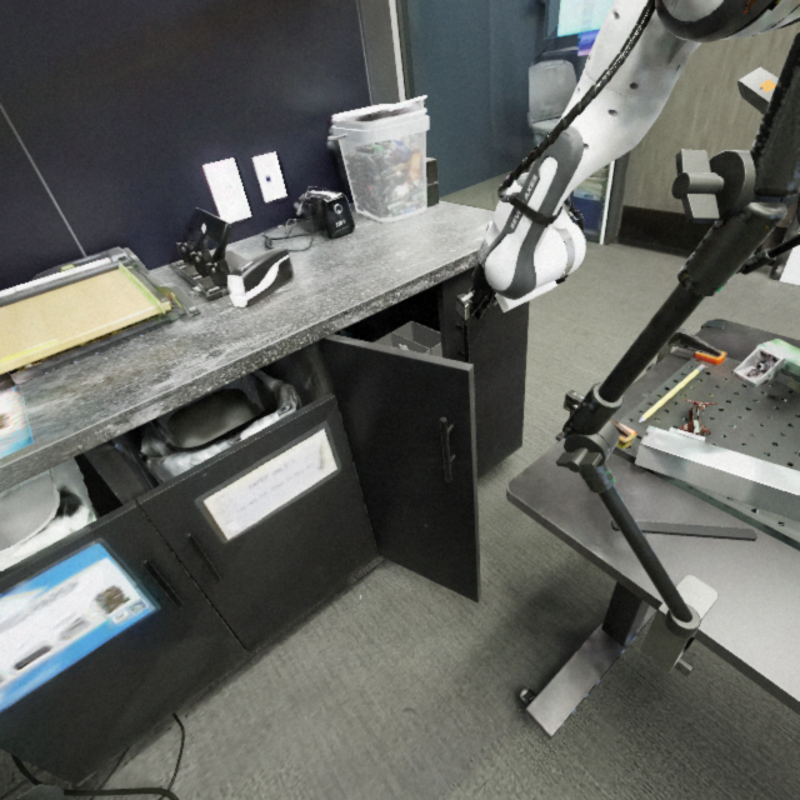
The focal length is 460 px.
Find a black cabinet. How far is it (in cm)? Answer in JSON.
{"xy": [154, 644], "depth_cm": 93.2}
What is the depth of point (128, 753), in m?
1.092
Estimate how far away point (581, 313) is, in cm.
242.3
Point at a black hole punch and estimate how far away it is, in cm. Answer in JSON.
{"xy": [206, 281], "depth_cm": 103.0}
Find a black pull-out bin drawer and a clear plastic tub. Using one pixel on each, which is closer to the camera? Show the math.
Black pull-out bin drawer: at (265, 519), depth ≈ 97.9 cm
Clear plastic tub: at (393, 171), depth ≈ 116.5 cm
Compare the depths: 97.9 < 116.5
Closer to the camera: black pull-out bin drawer
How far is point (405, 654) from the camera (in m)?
1.188
